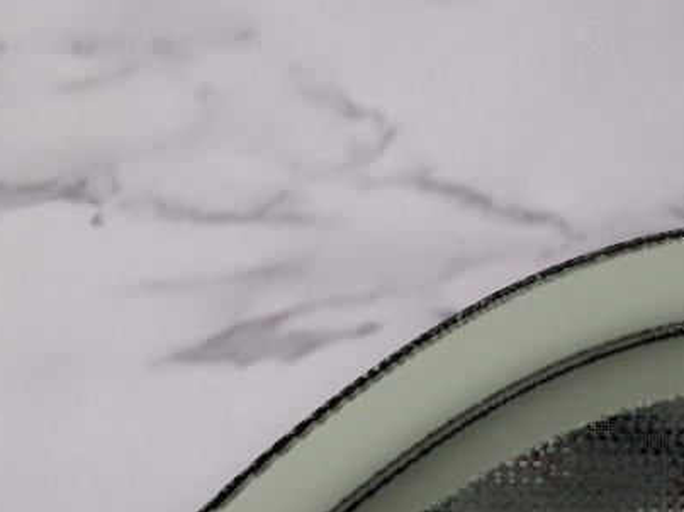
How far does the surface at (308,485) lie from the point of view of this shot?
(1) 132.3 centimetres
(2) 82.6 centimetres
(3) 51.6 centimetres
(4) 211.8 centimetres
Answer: 3
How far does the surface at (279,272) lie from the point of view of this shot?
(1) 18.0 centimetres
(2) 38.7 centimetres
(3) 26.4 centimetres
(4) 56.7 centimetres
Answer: 4
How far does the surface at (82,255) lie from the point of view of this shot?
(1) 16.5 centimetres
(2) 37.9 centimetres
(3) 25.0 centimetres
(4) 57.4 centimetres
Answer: 4
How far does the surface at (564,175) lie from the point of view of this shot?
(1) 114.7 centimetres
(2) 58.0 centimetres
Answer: 2
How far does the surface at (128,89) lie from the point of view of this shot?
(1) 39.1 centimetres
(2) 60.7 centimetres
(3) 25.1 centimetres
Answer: 2
